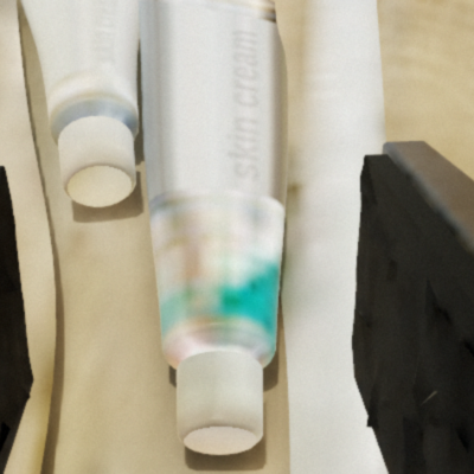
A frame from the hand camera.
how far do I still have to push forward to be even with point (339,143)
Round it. Around 9 centimetres forward.
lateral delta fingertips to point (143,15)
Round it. Roughly 1 centimetre left.
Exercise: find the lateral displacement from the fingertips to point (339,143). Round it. Estimate: 3 centimetres right.
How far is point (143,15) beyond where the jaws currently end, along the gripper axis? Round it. Point (143,15) is 12 centimetres ahead.
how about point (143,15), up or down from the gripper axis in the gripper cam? That's a move up.
